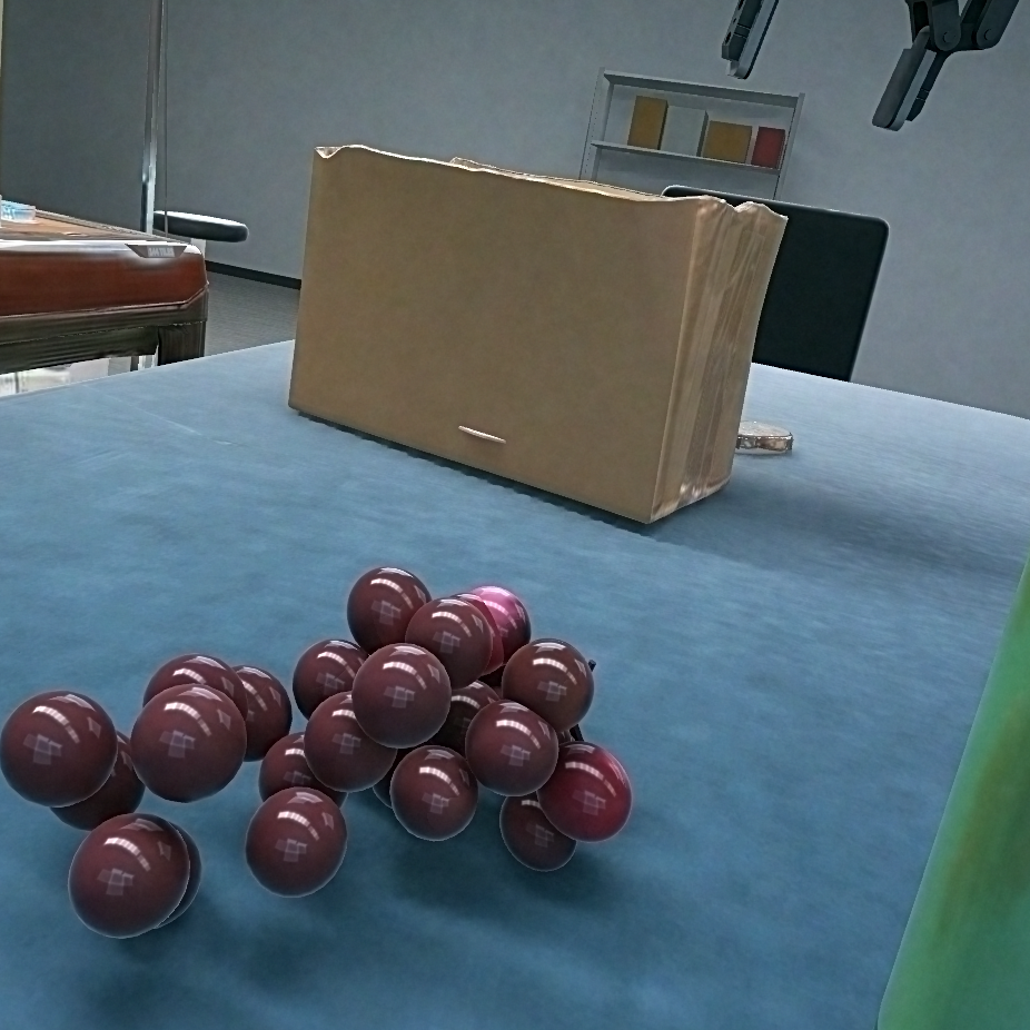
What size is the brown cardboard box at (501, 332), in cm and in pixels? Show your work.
Physical span ≈ 25.5 cm
Endpoints: (299, 302), (749, 370)
Span in the image = sqrt((749 - 299)^2 + (370 - 302)^2) = 455 px
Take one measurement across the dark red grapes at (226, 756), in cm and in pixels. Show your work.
Physical span ≈ 10.5 cm
Endpoints: (13, 790), (592, 698)
Span in the image = sqrt((592 - 13)^2 + (790 - 698)^2) = 586 px
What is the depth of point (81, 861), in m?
0.14
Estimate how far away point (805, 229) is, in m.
1.73
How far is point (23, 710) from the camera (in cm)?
15.3
